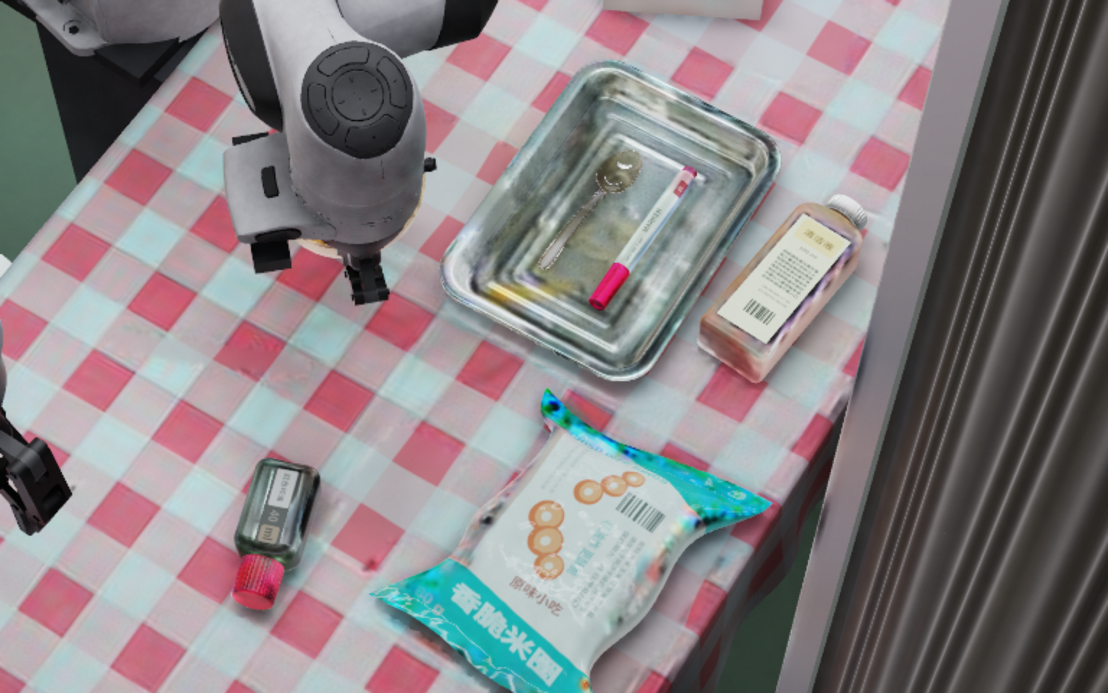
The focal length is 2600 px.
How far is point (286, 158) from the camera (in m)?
1.71
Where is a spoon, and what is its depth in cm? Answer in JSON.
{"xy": [626, 172], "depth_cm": 204.5}
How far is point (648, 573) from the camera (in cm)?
183.7
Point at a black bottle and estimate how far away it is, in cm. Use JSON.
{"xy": [277, 533], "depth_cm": 185.1}
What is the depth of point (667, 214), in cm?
201.3
